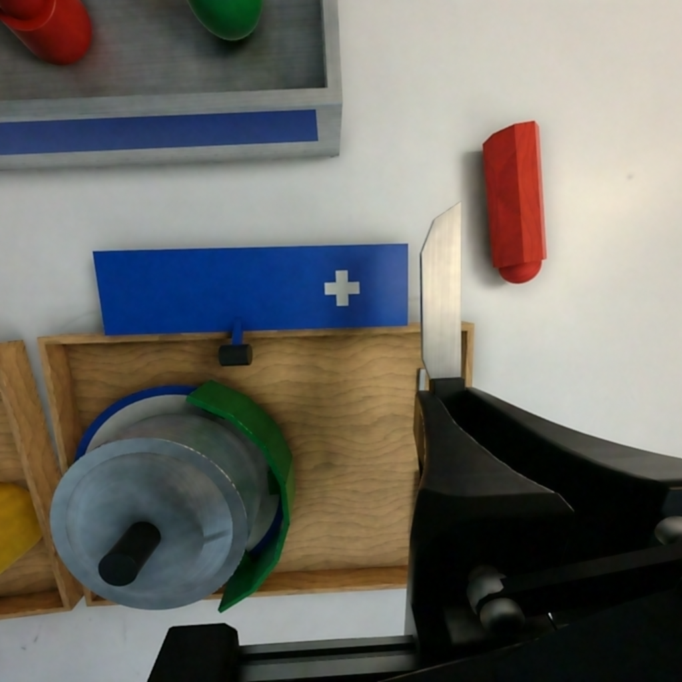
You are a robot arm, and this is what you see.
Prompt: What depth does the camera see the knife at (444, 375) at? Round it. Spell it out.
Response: Twelve centimetres.

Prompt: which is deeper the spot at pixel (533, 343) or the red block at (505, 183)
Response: The spot at pixel (533, 343).

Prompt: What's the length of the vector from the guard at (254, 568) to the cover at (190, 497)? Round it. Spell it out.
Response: Seven centimetres.

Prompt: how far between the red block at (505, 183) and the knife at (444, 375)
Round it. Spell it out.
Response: Eleven centimetres.

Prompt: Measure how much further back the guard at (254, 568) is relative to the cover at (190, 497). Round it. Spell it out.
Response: Four centimetres.

